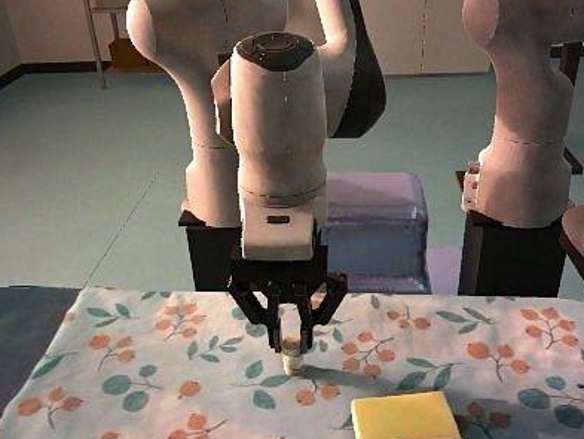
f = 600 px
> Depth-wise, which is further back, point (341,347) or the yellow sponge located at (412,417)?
That would be point (341,347).
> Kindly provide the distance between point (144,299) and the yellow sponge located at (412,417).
Around 16.8 inches, point to point.
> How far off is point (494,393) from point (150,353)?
Around 16.4 inches, point to point.
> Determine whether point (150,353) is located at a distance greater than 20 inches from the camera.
yes
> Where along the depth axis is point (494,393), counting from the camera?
Its depth is about 26.5 inches.
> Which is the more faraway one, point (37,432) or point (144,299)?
Point (144,299) is the farther one.
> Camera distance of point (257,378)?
I'd say 28.0 inches.
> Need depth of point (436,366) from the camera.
That's 28.0 inches.
